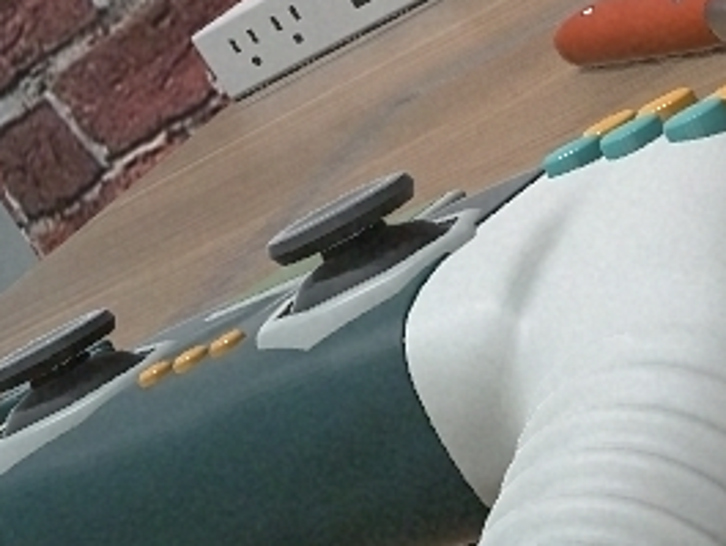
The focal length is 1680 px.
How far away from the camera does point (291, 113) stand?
0.707 meters

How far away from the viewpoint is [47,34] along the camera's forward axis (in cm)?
97.0

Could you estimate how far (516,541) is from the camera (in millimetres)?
127

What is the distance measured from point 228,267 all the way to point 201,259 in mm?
39

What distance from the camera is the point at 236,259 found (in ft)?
1.592

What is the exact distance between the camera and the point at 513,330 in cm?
15.6

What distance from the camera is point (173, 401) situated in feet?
0.614

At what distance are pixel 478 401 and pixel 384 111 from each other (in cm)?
41.8

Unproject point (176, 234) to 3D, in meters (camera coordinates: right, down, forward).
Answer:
(-0.063, -0.013, 0.591)

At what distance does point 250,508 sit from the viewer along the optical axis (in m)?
0.179

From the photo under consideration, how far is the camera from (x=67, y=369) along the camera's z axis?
0.693 ft

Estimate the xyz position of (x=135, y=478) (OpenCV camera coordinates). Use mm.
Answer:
(-24, 22, 187)

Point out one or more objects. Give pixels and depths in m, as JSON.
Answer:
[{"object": "white game controller", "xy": [530, 360], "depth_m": 0.154}]

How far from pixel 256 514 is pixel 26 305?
18.92 inches
